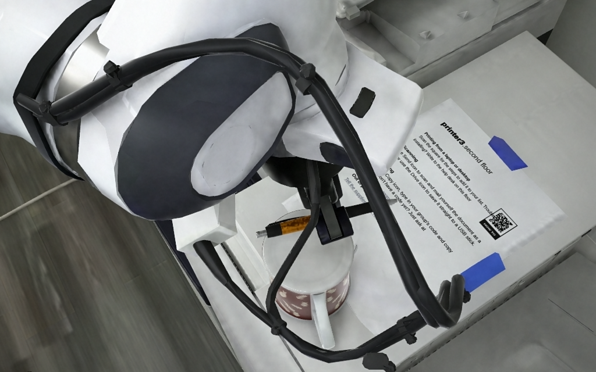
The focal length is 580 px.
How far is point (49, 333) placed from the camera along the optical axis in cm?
165.5

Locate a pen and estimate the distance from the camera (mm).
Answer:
(276,226), 544 mm

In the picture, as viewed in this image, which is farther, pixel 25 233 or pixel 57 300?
pixel 25 233

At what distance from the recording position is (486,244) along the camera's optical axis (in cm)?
67.5

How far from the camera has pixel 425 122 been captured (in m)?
0.765

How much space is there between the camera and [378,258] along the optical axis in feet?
2.204

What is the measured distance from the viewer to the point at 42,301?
5.591 ft

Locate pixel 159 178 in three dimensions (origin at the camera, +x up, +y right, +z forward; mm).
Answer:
(3, -61, 254)

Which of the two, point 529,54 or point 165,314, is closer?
point 529,54

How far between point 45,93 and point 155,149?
0.063 metres

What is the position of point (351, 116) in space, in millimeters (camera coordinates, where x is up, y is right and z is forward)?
(42, 33, 353)

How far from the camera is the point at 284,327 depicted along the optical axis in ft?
1.111

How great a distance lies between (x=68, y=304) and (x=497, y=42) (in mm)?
1394

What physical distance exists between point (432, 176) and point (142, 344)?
118.3 centimetres

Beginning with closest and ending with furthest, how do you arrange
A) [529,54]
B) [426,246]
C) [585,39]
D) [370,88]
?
1. [370,88]
2. [426,246]
3. [529,54]
4. [585,39]

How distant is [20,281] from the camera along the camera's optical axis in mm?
1737

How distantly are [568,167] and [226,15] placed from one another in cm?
59.8

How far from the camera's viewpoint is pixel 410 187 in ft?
2.353
